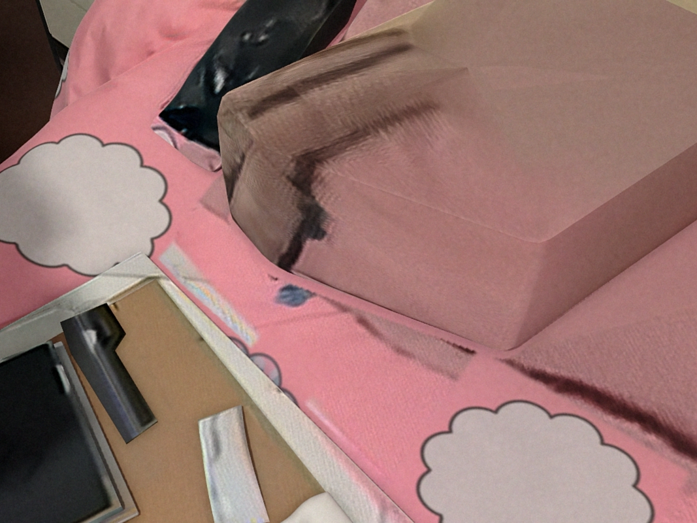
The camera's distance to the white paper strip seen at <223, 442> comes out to 91.6 centimetres.
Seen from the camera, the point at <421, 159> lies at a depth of 85.0 centimetres.
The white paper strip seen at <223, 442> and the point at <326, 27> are 50.6 centimetres apart.
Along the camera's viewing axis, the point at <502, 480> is 92.1 centimetres out.
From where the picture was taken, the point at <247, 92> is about 89.8 centimetres away.
